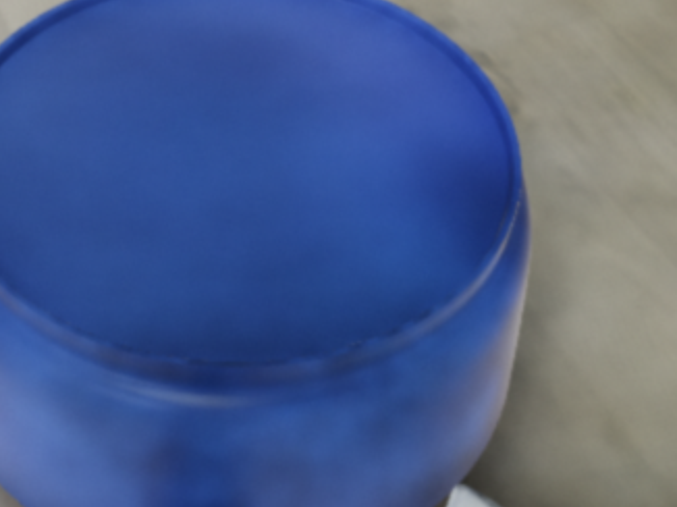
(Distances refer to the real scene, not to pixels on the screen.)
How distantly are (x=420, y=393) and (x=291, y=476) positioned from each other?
0.075ft

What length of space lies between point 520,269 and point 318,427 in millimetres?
45

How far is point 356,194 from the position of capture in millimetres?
207

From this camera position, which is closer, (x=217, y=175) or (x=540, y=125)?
(x=217, y=175)

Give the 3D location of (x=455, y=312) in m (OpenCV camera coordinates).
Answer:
(0.017, 0.009, 0.196)

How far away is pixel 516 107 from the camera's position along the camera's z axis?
0.294m

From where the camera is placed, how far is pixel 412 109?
222 millimetres

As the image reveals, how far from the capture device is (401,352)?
19.0cm

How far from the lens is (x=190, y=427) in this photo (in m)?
0.184

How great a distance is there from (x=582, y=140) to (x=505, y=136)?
0.076 m

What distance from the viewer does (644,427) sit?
238 mm

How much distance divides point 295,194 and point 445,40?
0.046 meters

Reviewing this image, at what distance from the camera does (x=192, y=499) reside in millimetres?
195

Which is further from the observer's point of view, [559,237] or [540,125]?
[540,125]

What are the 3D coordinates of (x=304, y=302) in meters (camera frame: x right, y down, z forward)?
(-0.005, 0.007, 0.191)

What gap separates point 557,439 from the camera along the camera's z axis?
234mm

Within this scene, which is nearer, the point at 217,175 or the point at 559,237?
the point at 217,175

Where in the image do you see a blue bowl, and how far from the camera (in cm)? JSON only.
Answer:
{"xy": [329, 343], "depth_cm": 18.6}
